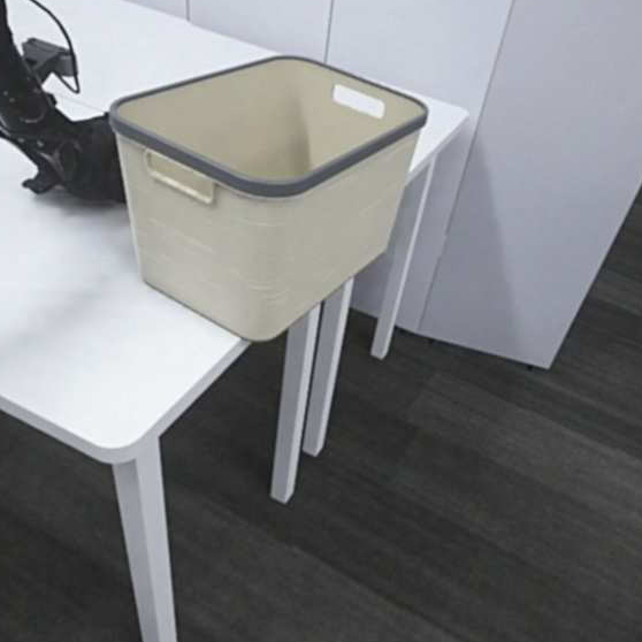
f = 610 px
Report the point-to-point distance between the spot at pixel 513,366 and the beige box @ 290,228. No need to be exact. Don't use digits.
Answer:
one hundred forty-five centimetres
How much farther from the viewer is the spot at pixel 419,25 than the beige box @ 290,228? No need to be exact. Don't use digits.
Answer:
eighty-one centimetres
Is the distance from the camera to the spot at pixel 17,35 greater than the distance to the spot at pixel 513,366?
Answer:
nope
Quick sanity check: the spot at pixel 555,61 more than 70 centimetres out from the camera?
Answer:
yep
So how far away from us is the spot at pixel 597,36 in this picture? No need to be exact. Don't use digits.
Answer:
one hundred thirty-three centimetres
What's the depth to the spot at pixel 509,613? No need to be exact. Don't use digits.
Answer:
one hundred twenty-seven centimetres
